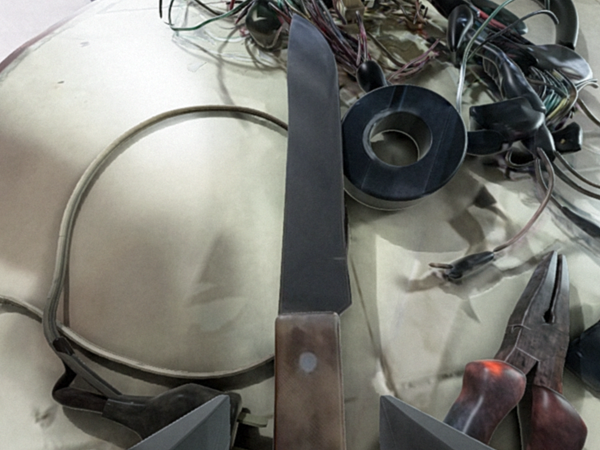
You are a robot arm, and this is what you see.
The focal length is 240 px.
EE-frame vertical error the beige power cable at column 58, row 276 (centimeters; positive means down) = -2.6
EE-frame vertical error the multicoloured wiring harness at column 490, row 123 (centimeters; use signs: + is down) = -11.4
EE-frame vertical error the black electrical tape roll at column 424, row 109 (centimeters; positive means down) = -11.9
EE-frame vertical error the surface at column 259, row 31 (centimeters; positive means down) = -20.5
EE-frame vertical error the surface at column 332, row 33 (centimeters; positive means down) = -18.2
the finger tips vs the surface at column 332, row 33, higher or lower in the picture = lower
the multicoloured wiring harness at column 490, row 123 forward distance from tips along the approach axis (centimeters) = 8.5
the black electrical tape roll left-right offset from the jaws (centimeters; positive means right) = 7.1
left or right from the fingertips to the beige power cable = left
